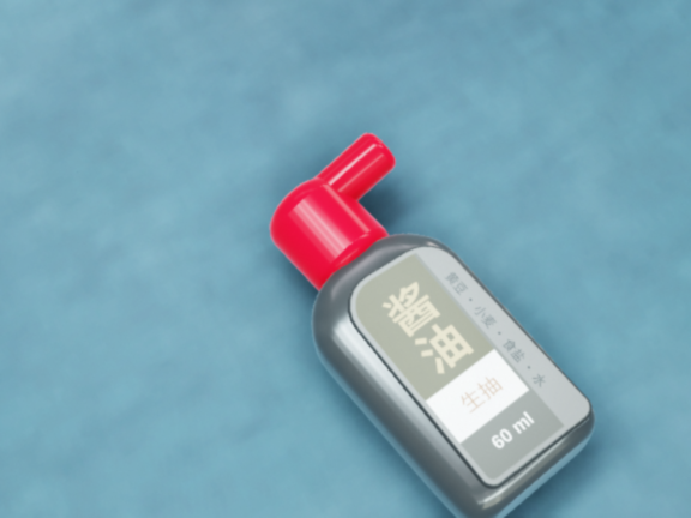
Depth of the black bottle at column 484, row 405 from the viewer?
Approximately 0.34 m.
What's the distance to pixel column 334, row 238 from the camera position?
Approximately 0.36 m.
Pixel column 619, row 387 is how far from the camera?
Approximately 0.37 m.
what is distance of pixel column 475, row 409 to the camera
Approximately 0.34 m.
